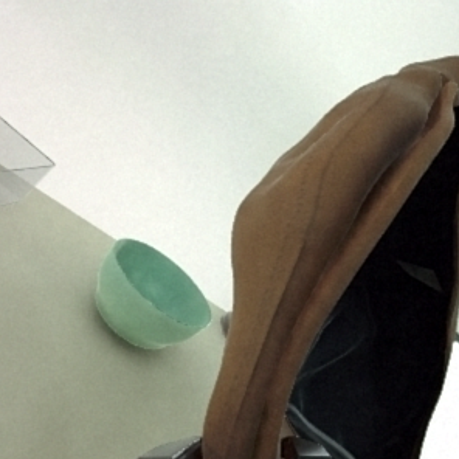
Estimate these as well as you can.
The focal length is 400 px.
**Determine whether the green bowl at (149, 276) is narrower than 6.3 cm.**
nope

**Along the viewing direction, how far away is the green bowl at (149, 276), in centimetres? Roughly is fine.**
47 cm

